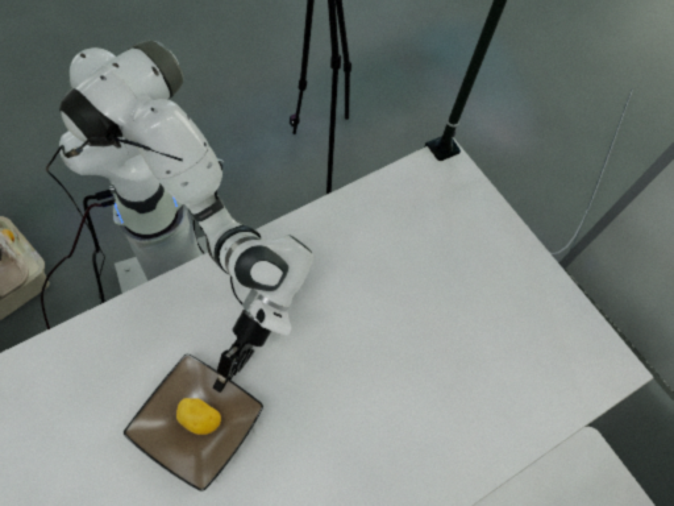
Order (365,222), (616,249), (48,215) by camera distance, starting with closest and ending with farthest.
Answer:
(365,222) → (616,249) → (48,215)

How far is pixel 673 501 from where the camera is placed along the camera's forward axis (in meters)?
2.070

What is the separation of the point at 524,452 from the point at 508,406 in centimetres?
10.2

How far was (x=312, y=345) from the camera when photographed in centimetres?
144.4

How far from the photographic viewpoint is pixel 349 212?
63.55 inches

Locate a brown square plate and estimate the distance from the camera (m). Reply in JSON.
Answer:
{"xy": [166, 451], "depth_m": 1.278}

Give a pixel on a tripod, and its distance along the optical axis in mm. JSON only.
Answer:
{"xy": [333, 36], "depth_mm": 1859}

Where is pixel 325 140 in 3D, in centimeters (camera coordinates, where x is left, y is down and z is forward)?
(4.7, -47.5, 266.0)

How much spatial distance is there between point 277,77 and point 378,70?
1.508 feet

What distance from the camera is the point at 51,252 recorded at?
2.345 metres

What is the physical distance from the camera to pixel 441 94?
2.817 metres

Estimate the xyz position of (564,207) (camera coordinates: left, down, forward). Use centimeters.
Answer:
(-92.8, -18.6, 257.7)

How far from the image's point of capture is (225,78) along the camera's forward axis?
2.782m

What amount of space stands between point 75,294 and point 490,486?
161.7cm

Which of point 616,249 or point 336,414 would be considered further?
point 616,249

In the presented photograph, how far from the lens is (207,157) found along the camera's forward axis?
1093mm

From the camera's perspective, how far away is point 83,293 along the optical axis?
7.475 feet

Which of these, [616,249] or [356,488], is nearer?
[356,488]

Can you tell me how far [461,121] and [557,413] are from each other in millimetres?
1633
